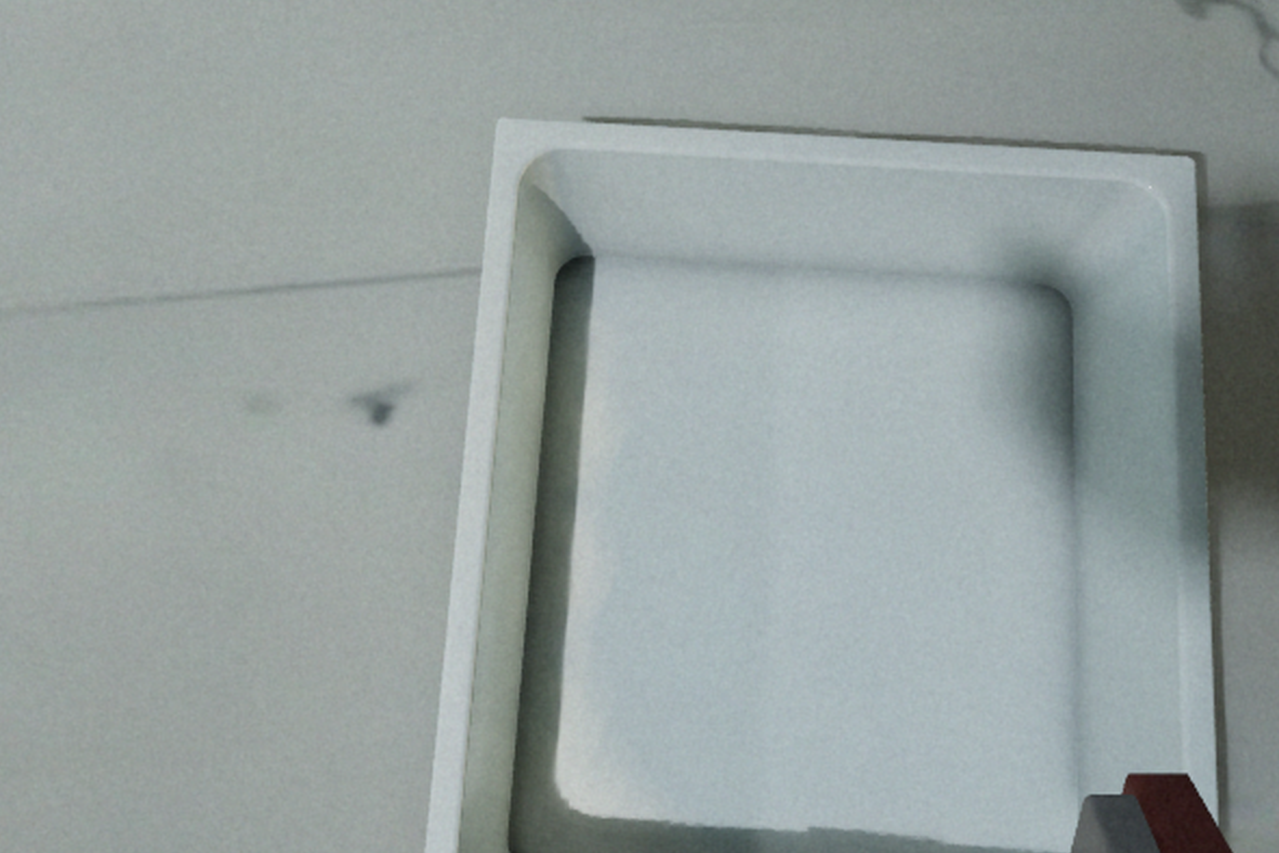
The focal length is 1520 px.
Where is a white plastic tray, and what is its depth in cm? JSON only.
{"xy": [713, 477], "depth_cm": 61.0}
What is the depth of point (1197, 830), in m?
0.092
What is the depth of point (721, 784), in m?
0.578
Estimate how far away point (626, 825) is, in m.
0.575
